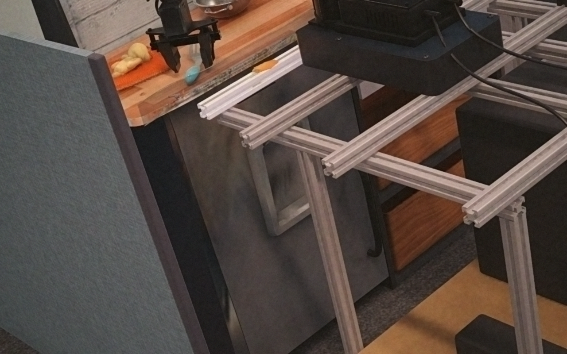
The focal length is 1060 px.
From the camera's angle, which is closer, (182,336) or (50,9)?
(182,336)

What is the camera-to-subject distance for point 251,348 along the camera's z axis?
1613mm

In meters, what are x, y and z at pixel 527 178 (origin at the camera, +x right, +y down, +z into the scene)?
(0.240, 0.001, 1.045)

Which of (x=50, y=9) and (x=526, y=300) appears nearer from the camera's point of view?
(x=526, y=300)

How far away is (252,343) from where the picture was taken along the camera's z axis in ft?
5.290

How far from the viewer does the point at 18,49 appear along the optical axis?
50.44 inches

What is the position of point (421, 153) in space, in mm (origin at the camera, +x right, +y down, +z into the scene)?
(233, -40, 1789)

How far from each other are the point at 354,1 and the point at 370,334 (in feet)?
2.075

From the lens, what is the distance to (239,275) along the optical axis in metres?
1.560

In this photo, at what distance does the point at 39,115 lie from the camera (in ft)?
4.389

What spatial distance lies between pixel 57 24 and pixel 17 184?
235 millimetres

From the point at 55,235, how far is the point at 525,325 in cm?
70.8

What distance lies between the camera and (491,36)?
49.80 inches

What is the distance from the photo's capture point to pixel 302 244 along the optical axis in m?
1.633

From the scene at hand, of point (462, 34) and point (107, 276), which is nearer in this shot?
point (462, 34)

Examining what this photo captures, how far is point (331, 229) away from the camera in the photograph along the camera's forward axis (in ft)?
4.372

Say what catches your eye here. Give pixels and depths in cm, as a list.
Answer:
- yellow toy (128, 62): 147.7 cm

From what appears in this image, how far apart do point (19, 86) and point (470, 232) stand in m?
0.899
